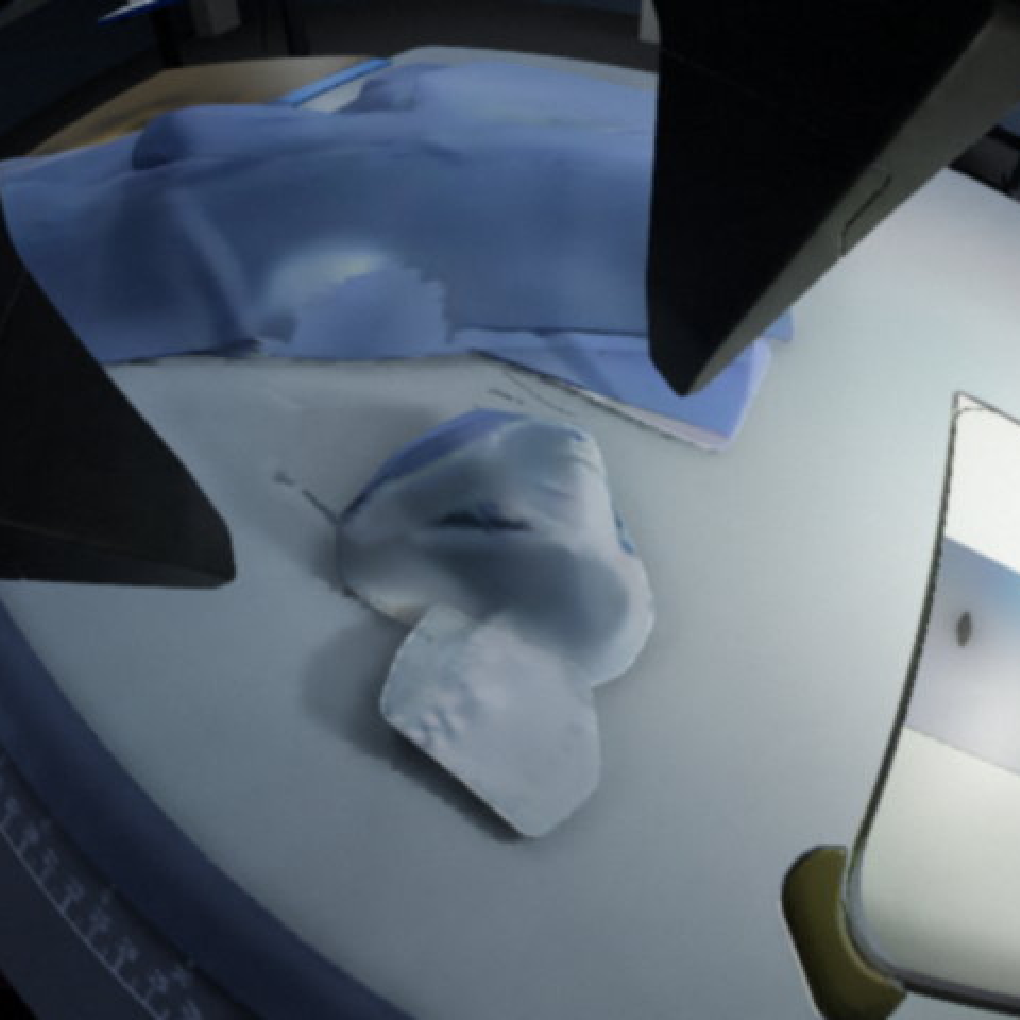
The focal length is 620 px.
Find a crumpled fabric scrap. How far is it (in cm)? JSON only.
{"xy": [481, 534], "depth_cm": 12.6}
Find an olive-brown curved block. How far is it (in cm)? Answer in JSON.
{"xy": [814, 925], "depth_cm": 9.4}
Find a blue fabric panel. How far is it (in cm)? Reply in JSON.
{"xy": [647, 398], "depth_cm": 16.4}
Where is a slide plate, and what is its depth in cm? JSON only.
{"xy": [999, 659], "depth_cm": 12.5}
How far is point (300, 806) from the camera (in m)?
0.106
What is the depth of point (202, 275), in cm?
17.4
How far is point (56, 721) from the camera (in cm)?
10.6
